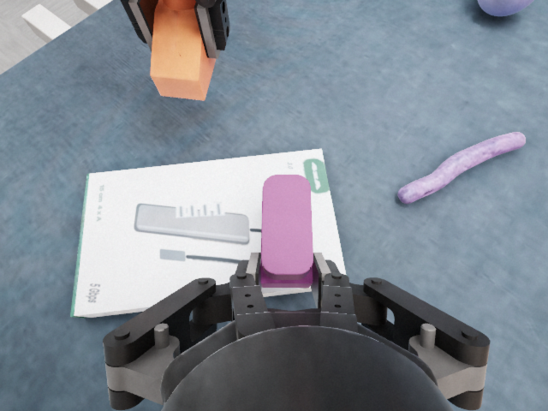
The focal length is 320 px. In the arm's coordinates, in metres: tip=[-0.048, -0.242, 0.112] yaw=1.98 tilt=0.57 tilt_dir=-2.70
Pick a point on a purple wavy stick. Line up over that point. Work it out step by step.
Purple wavy stick: at (462, 162)
Spot straight below the gripper: (285, 279)
Offset right in the image: about 0.148 m
Offset up in the image: about 0.098 m
Image right, in the arm's axes = (cos(yaw), sin(yaw)) = (cos(1.98), sin(1.98)) = (-0.398, 0.917)
Image up, in the arm's axes = (-sin(yaw), cos(yaw)) = (-0.917, -0.398)
Move = offset right * image right + offset up * image up = 0.148 * (-0.398, 0.917) + 0.098 * (-0.917, -0.398) = (-0.149, 0.097) m
New position = tip + move = (-0.048, -0.242) + (-0.149, 0.097) = (-0.197, -0.145) m
Distance to move = sqrt((-0.149)^2 + 0.097^2) = 0.178 m
Lined up before the move (within 0.02 m)? 0.178 >= 0.02, so no
